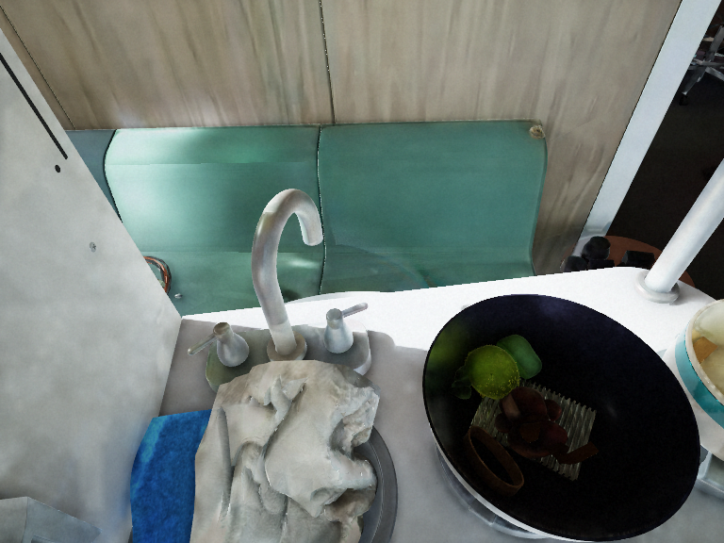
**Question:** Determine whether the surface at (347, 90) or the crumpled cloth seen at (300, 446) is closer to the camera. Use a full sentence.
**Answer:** Out of the surface at (347, 90) and the crumpled cloth seen at (300, 446), closest to the camera is the crumpled cloth seen at (300, 446).

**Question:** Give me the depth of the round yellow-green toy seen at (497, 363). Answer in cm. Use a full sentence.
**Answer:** In camera coordinates, the round yellow-green toy seen at (497, 363) has a depth of 32.3 cm.

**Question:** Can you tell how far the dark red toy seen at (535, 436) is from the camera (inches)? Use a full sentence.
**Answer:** The dark red toy seen at (535, 436) appears at a camera distance of 11.0 in.

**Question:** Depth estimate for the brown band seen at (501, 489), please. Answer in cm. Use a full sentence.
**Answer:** The distance from the camera to the brown band seen at (501, 489) is 28.7 cm.

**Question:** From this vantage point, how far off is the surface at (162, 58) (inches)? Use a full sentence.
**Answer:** From where the picture was taken, the surface at (162, 58) is about 54.8 in away.

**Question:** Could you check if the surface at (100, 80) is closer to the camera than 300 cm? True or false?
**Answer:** True.

